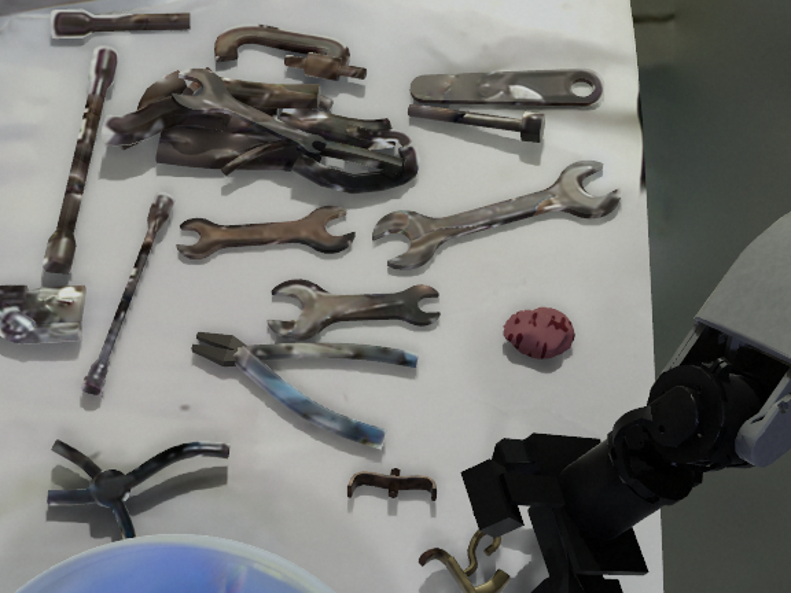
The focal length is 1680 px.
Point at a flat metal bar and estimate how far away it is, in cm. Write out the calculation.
Location: (547, 87)
Edges: (410, 87), (603, 87)
Apparent span = 603 - 410 = 193 px
Physical span ≈ 16.1 cm
Depth = focal length · physical span / apparent span = 1680 · 16.1 / 193 = 140.1 cm
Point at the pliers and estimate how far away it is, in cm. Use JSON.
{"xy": [269, 380], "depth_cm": 128.3}
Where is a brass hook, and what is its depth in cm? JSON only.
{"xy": [495, 586], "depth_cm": 119.0}
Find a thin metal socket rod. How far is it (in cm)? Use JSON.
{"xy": [161, 201], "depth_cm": 136.1}
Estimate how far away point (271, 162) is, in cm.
138.0
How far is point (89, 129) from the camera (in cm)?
140.0
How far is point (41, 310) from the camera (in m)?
1.32
